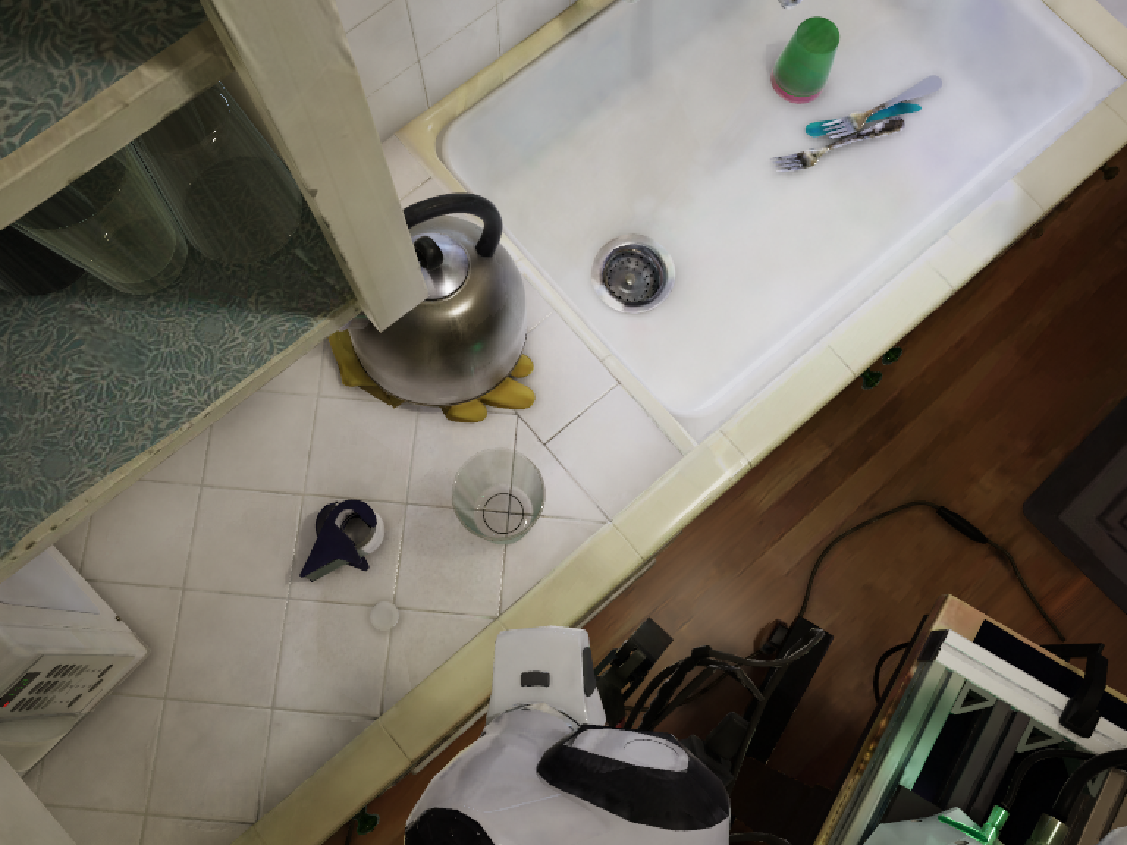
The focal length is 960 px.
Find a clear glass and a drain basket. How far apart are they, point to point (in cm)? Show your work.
Clear glass: at (505, 487), depth ≈ 101.1 cm
Drain basket: at (637, 286), depth ≈ 131.1 cm
Offset across the image ≈ 30.1 cm
Depth offset = 131.1 − 101.1 = 30.0 cm
Distance = √(offset across the image² + depth offset²) = √(30.1² + 30.0²) = 42.5 cm
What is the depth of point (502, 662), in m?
0.655
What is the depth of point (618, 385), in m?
1.059
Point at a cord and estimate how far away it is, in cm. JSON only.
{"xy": [957, 522], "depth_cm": 192.4}
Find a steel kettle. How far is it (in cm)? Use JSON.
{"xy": [418, 351], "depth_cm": 93.3}
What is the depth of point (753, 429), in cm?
104.1
